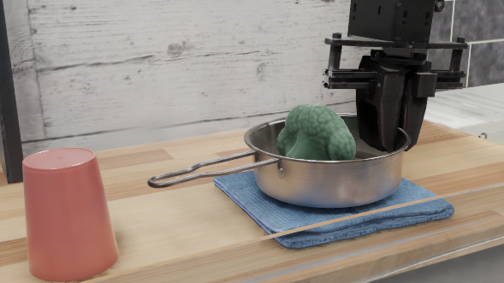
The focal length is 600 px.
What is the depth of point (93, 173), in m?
0.274
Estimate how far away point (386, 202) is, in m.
0.337
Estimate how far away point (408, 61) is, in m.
0.339
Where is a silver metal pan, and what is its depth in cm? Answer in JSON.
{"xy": [361, 185], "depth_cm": 31.6}
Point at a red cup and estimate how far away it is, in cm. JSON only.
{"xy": [74, 227], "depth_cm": 27.0}
